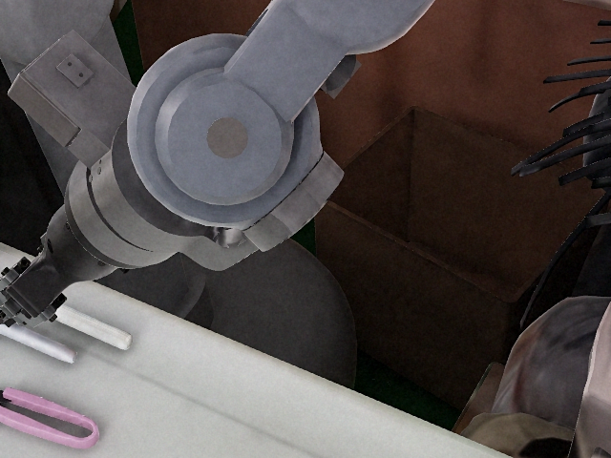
How far is the spot at (600, 102) beyond the pink handled thread snips at pixel (13, 395) as seen from the camera?
Roughly 12.5 inches
Find which of the spot at (583, 182) and the white rod at pixel (82, 319) lies farther from the camera.
The spot at (583, 182)
Please report the distance between the lens and the pen at pixel (33, 339).
Roughly 32.3 inches
When you look at this photo, can you tell me which of the two, the spot at (208, 215) or the spot at (298, 264), is positioned farther away from the camera that took it?
The spot at (298, 264)
What's the depth of the spot at (47, 61) in this frame?
Roughly 24.4 inches
Check: the spot at (388, 90) nearer than 30 inches to camera? Write 1 for yes and 0 for no.
0
What's the camera depth reading for the spot at (530, 267)?
Roughly 71.1 inches
Between the pink handled thread snips at pixel (13, 395) and the white rod at pixel (82, 319), how far is it?
Roughly 2.9 inches
